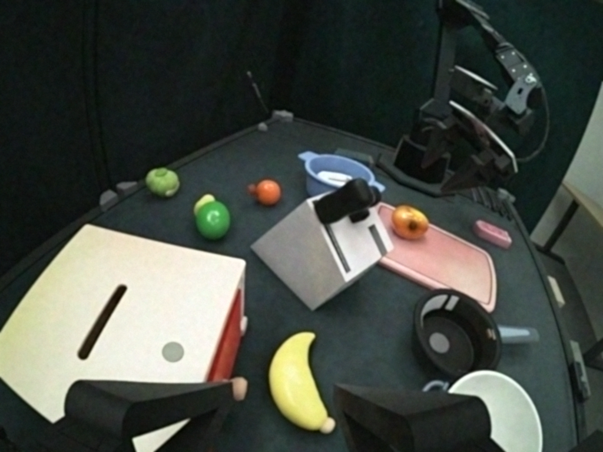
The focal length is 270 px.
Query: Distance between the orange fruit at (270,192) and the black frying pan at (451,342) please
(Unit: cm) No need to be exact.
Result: 30 cm
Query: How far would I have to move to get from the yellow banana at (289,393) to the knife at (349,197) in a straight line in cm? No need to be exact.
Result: 15 cm
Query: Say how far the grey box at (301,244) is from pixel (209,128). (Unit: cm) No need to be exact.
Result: 49 cm
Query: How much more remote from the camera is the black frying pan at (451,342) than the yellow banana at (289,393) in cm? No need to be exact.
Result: 8 cm
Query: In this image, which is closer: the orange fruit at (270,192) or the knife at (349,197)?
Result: The knife
